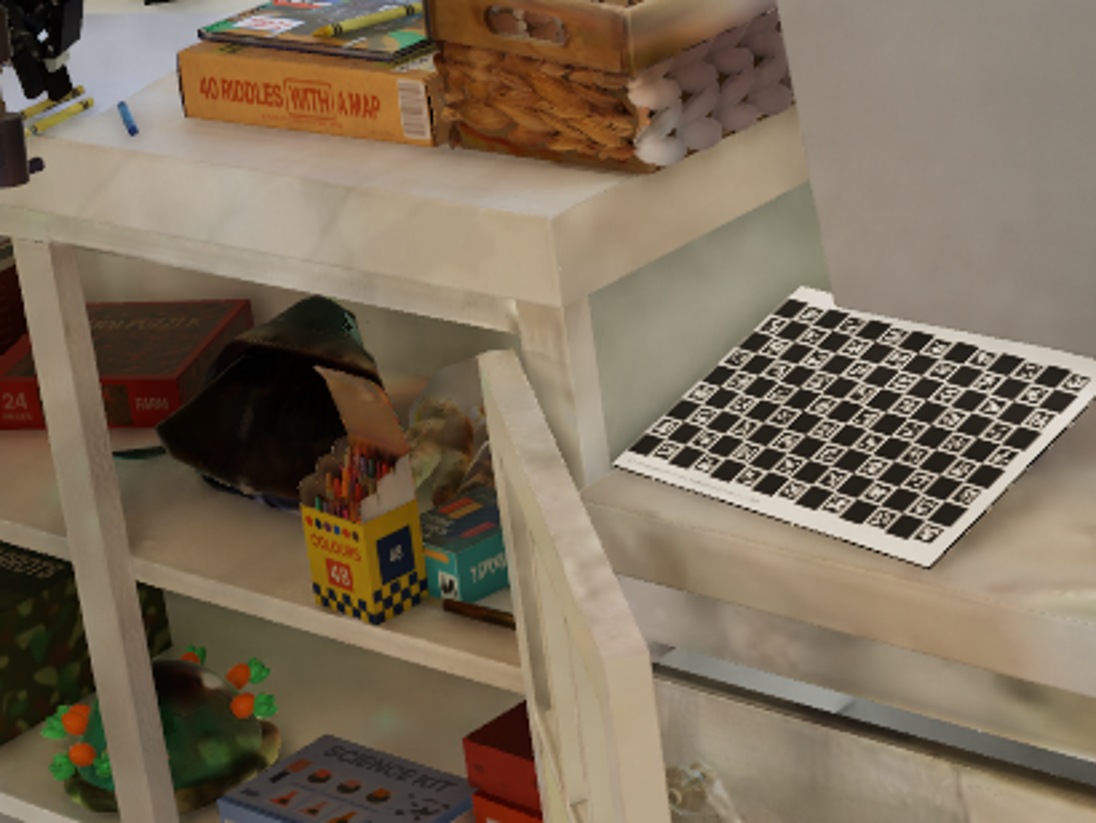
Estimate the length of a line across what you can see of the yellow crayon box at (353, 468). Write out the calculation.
True size ≈ 19.6 cm
Endpoints: (341, 371), (374, 624)
Apparent size = √((374 - 341)² + (624 - 371)²) = 255 px
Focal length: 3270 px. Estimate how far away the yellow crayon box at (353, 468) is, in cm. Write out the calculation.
Distance from the camera = focal length × true size / apparent size = 3270 × 19.6 / 255 = 251.3 cm
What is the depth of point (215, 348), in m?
3.023
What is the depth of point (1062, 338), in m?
2.118
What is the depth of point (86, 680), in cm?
311.1
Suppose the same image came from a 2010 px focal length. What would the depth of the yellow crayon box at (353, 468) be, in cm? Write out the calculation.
Distance from the camera = focal length × true size / apparent size = 2010 × 19.6 / 255 = 154.5 cm
